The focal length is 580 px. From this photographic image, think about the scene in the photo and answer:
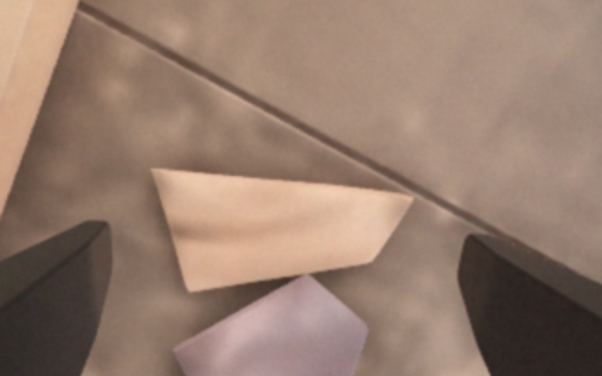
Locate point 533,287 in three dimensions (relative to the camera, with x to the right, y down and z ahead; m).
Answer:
(0.035, 0.015, 0.089)

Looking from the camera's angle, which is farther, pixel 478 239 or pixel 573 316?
pixel 478 239

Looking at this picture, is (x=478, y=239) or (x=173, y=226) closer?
(x=478, y=239)

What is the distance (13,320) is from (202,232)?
0.205 feet

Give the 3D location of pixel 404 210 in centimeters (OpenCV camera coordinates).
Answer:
(2.3, 0.5, 13.3)

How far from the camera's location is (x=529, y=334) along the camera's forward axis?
9.0 cm

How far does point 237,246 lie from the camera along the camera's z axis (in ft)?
0.431

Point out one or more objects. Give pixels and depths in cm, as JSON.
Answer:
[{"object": "tan chip", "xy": [243, 217], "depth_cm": 12.9}, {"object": "flat purple scrap", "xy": [243, 364], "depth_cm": 14.0}]

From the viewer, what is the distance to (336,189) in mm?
130

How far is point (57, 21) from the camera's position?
0.330 feet

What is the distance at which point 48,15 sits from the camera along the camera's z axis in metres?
0.093

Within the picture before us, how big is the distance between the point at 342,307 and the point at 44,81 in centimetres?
8.3

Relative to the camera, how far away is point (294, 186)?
128 millimetres

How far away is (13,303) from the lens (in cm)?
6.9

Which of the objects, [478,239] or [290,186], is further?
[290,186]

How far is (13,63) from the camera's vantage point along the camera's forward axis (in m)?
0.086

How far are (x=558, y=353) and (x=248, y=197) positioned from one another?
6.8 centimetres
